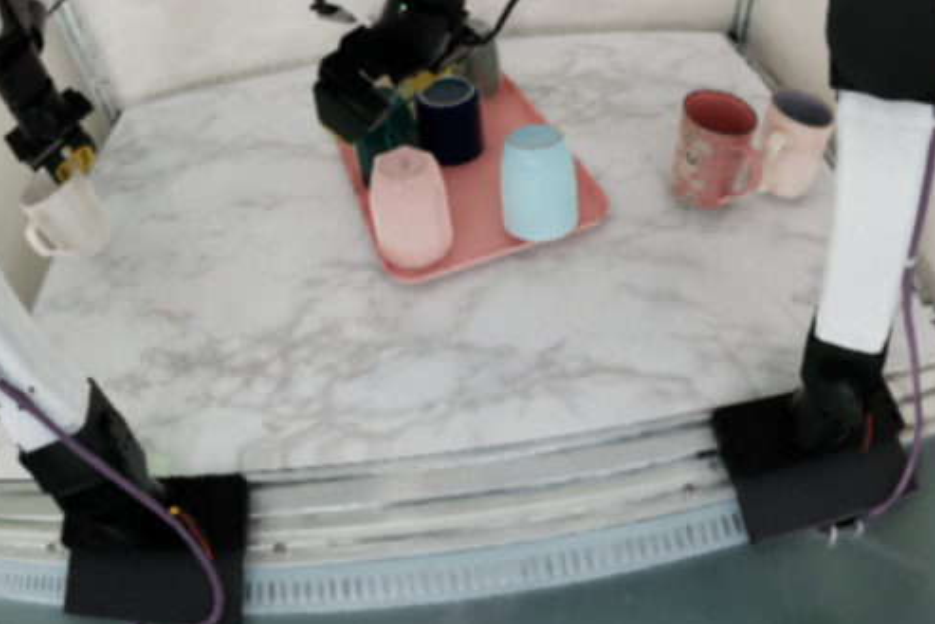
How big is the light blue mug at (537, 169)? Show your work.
Real size ≈ 12.1 cm
Edge pixels: (535, 125), (541, 240)
Size in pixels = √((541 - 535)² + (240 - 125)²) = 115 px
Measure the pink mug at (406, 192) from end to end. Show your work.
Real size ≈ 12.7 cm
Edge pixels: (399, 148), (419, 267)
Size in pixels = √((419 - 399)² + (267 - 148)²) = 121 px
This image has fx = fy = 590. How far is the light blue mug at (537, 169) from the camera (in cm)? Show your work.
Depth = focal length · real size / size in pixels = 590 · 12.1 / 115 = 62.1 cm
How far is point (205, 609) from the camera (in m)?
0.40
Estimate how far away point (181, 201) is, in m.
0.73
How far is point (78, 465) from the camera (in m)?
0.35
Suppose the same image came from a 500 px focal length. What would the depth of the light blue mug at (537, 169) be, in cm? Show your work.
Depth = focal length · real size / size in pixels = 500 · 12.1 / 115 = 52.6 cm
